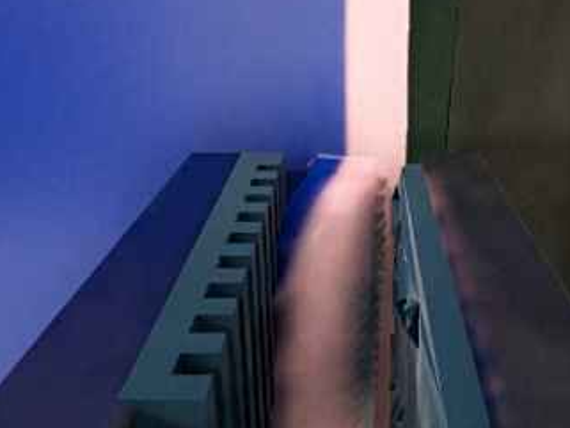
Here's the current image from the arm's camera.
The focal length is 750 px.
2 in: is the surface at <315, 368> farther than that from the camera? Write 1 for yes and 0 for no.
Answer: 1
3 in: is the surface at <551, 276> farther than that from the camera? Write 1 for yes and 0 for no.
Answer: 0
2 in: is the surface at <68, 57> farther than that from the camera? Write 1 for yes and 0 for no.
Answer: 1
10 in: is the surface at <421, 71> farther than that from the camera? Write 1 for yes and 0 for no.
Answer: 1
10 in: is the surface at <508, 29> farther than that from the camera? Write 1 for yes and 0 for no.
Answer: 1
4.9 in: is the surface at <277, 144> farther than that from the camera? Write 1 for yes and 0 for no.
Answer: 0
